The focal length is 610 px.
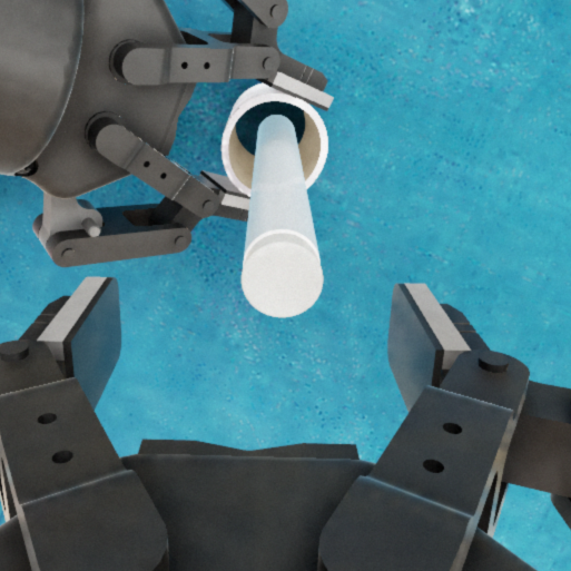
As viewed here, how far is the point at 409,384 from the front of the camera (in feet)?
0.445

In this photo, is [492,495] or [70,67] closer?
[492,495]

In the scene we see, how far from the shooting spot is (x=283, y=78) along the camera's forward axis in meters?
0.242

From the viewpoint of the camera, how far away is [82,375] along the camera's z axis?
12.1 cm

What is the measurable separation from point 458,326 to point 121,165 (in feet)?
0.431

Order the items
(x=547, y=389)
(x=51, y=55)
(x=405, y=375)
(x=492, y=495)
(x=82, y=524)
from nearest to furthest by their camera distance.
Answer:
(x=82, y=524) < (x=492, y=495) < (x=547, y=389) < (x=405, y=375) < (x=51, y=55)

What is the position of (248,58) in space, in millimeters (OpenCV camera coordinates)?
(-14, -86, 226)

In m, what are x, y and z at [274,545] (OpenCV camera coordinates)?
(-0.001, 0.029, 0.070)

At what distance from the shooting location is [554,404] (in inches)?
4.24

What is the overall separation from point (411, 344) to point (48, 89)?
0.388ft

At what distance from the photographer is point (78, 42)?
166 millimetres

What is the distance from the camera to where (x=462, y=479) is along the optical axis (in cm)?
7.3

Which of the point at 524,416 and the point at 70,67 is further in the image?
the point at 70,67

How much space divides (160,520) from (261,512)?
0.017m

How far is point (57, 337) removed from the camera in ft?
0.375

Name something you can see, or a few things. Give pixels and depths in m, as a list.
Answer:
- long tube [273, 175]: 0.210 m
- white hollow cylinder [243, 163]: 0.304 m

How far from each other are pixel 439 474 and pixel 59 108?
0.479 ft

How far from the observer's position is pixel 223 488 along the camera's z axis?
0.078 metres
